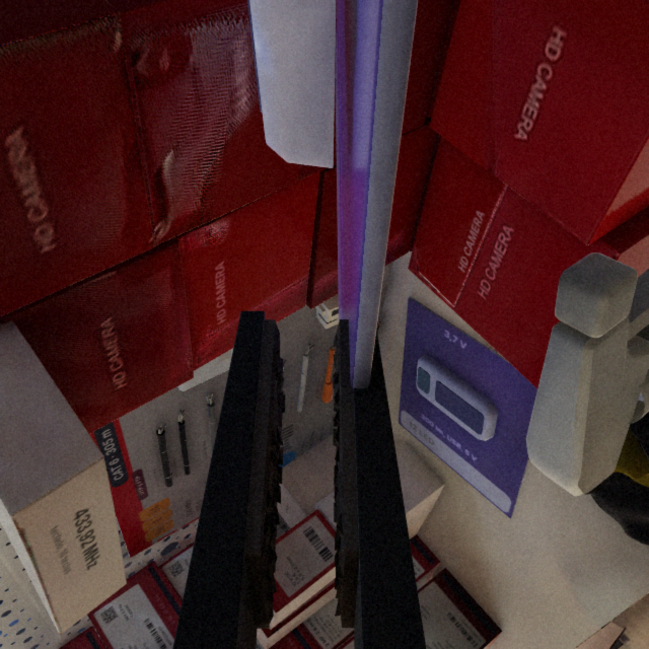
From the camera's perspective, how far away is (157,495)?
2.376ft

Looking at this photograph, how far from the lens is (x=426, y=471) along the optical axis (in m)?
0.78

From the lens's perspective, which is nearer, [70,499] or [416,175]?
[70,499]

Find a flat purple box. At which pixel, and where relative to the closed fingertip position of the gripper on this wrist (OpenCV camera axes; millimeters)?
(372, 144), offset (8, -24, -68)

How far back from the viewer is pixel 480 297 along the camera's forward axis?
445mm

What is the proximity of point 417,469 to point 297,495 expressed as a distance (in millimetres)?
135

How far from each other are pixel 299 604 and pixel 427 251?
44.0 centimetres

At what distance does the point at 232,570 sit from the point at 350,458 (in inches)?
0.93

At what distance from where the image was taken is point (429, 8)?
32.8 cm

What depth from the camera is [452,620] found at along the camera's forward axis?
2.738 feet

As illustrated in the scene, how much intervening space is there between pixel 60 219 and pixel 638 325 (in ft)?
0.68

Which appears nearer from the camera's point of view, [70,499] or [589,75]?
[70,499]

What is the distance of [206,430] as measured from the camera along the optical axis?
689mm

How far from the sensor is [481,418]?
0.64m

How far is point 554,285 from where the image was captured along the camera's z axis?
389mm

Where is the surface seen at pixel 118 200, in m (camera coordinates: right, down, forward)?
(-0.082, -0.049, 0.284)

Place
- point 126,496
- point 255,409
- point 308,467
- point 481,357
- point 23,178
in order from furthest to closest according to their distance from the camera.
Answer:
point 308,467 → point 126,496 → point 481,357 → point 23,178 → point 255,409

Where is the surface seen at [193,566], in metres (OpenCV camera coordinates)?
(-0.017, 0.031, 0.093)
